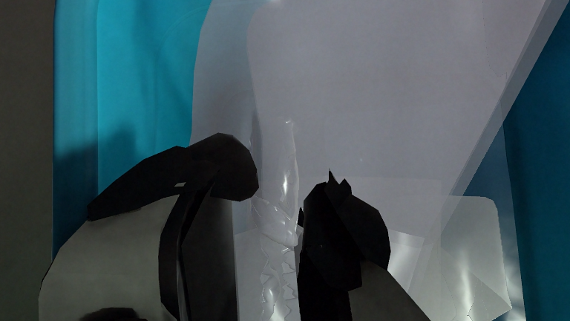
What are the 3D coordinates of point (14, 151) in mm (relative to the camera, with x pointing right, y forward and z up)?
(-110, 234, 3)

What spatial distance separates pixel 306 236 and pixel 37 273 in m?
0.155

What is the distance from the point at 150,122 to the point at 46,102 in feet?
0.323

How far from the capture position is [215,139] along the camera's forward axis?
0.101 m

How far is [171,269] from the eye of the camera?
81 millimetres

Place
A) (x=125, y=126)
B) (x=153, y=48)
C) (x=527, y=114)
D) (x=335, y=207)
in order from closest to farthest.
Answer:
(x=335, y=207) < (x=125, y=126) < (x=153, y=48) < (x=527, y=114)

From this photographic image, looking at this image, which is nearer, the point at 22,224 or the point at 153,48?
the point at 153,48

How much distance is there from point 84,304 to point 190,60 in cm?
12.0

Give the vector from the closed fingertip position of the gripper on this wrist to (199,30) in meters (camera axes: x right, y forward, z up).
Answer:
(-0.024, 0.048, 0.051)

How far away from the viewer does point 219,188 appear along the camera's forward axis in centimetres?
9.1

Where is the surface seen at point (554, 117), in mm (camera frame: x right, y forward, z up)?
(84, 181, 13)

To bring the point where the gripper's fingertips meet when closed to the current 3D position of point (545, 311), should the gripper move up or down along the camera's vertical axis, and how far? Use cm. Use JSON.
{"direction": "down", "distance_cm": 4.0}

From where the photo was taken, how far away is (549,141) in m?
0.185

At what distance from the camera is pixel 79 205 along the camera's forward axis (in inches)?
4.78

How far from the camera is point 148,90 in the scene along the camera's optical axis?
16.1cm

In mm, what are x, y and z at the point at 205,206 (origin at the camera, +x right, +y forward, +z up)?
(-12, 90, -7)

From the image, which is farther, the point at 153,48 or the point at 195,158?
the point at 153,48

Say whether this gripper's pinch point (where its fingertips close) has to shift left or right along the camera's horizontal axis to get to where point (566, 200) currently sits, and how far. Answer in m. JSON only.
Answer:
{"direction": "right", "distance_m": 0.088}

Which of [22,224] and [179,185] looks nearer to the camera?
[179,185]

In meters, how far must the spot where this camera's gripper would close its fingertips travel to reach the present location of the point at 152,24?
0.065

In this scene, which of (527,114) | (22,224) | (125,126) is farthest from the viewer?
(22,224)

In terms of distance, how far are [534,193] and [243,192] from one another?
0.143 meters

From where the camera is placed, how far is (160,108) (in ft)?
0.550

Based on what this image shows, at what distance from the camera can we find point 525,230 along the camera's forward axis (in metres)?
0.206

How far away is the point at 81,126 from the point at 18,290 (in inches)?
5.15

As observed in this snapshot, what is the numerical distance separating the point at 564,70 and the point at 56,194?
14.5 cm

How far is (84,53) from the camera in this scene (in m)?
0.127
